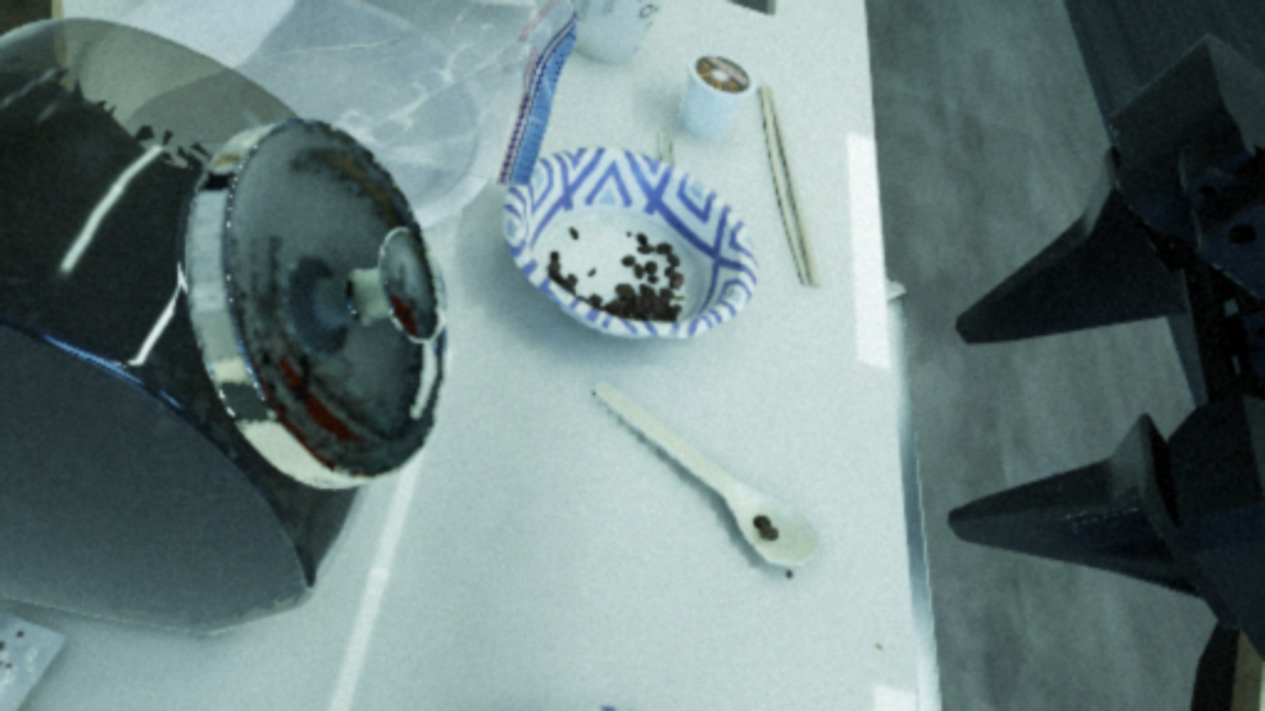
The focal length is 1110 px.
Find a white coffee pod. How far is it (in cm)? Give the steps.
Location: (725, 75)
Edge pixels: (709, 140), (725, 54)
Span in pixels = sqrt((725 - 709)^2 + (140 - 54)^2) = 87 px
Actual span: about 6.1 cm
Depth = focal length * actual span / span in pixels = 1110 * 6.1 / 87 = 77.8 cm
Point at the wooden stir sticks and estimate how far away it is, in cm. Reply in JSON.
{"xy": [804, 235], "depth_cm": 74.1}
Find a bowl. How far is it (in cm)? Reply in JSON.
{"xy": [539, 220], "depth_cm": 65.5}
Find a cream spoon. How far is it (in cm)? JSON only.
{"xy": [801, 546], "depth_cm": 56.9}
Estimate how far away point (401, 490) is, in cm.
52.7
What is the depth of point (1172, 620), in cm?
181.0
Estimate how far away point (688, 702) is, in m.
0.50
